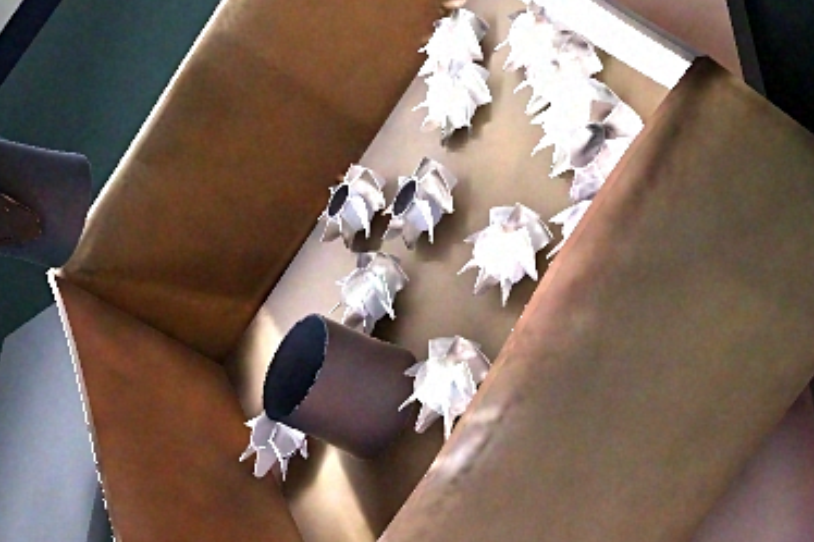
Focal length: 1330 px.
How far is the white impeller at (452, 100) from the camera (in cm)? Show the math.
Real size ≈ 4.1 cm
Edges: (436, 128), (475, 63)
Size in pixels = √((475 - 436)² + (128 - 63)²) = 76 px
Distance = focal length · real size / size in pixels = 1330 · 4.1 / 76 = 71.7 cm
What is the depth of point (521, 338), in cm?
38.5
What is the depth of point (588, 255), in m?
0.387
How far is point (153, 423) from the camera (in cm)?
65.1
